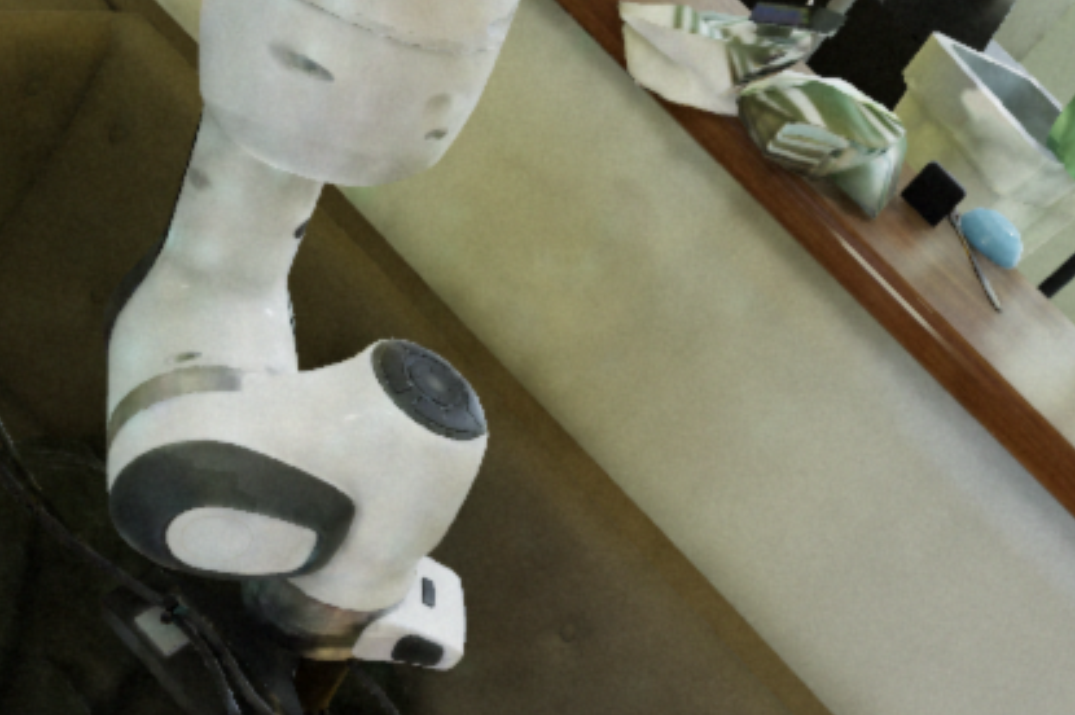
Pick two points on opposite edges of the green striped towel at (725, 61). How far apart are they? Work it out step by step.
Physical span ≈ 26.6 cm
Endpoints: (618, 0), (903, 162)
Apparent span = √((903 − 618)² + (162 − 0)²) = 328 px
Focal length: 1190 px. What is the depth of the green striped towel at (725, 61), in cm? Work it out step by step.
Distance from the camera = focal length × physical span / apparent span = 1190 × 26.6 / 328 = 96.5 cm
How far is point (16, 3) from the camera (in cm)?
113.1
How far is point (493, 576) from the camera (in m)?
1.072
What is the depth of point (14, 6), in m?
1.127
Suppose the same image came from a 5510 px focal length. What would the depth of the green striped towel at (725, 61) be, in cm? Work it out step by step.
Distance from the camera = focal length × physical span / apparent span = 5510 × 26.6 / 328 = 446.8 cm
